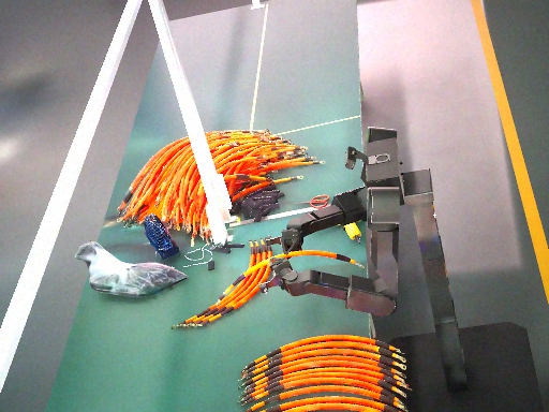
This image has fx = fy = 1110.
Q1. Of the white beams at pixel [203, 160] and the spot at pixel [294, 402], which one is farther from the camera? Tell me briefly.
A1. The white beams at pixel [203, 160] sit farther back.

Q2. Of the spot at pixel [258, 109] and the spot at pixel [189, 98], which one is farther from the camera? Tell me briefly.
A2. The spot at pixel [258, 109] sits farther back.

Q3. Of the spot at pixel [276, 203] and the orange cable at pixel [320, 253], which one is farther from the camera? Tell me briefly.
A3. The spot at pixel [276, 203] sits farther back.

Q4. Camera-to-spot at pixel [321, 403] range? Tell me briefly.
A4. It's roughly 368 centimeters from the lens.

